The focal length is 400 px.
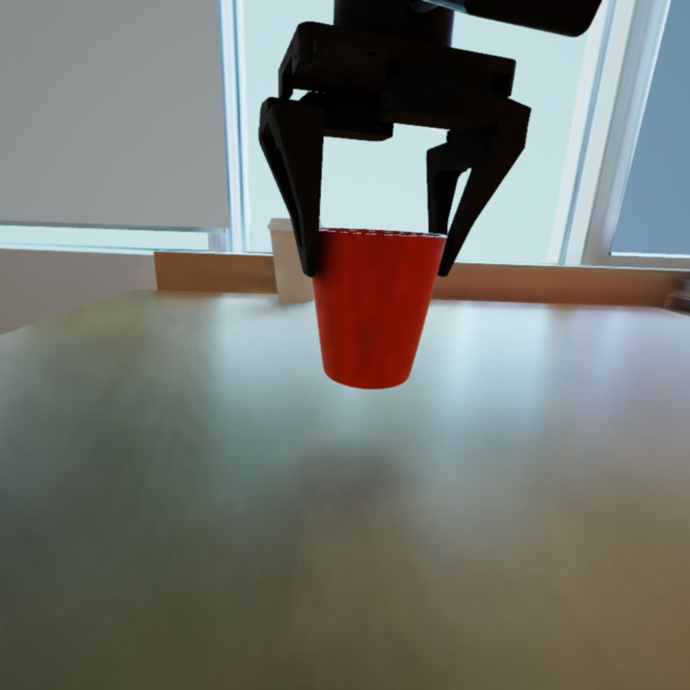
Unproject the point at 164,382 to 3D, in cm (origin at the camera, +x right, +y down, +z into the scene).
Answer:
(-14.6, 3.0, 32.4)

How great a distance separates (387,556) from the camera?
6.44 inches

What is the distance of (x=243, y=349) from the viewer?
412mm

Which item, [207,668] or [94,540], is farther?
[94,540]

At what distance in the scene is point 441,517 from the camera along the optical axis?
187mm

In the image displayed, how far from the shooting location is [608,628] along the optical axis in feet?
0.452

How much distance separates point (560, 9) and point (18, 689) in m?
0.243

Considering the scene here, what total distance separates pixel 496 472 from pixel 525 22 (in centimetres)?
19.9

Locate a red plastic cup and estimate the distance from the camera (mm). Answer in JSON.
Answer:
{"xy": [370, 331], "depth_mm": 208}

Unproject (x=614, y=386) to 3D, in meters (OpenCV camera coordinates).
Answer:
(0.236, 0.037, 0.349)

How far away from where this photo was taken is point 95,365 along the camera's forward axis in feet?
1.161

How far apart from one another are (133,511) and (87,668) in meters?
0.070

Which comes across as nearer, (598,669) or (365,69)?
(598,669)

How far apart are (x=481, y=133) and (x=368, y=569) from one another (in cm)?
20.5

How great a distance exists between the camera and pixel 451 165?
0.724 feet

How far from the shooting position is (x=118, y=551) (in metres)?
0.161

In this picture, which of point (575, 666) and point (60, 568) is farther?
point (60, 568)

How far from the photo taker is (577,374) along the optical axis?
0.376 meters
